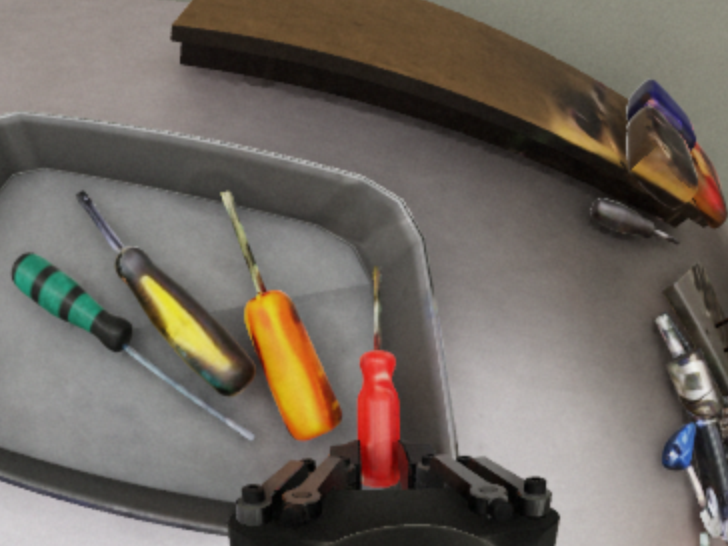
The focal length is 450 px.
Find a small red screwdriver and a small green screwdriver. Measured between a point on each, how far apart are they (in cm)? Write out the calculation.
Small red screwdriver: pixel (377, 385), depth ≈ 21.9 cm
Small green screwdriver: pixel (59, 295), depth ≈ 22.6 cm
Offset across the image ≈ 19.4 cm
Depth offset = 22.6 - 21.9 = 0.7 cm
Straight-line distance = sqrt(offset across the image^2 + depth offset^2) = sqrt(19.4^2 + 0.7^2) = 19.4 cm
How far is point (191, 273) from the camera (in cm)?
29.0
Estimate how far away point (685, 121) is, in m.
0.443
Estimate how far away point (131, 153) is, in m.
0.278
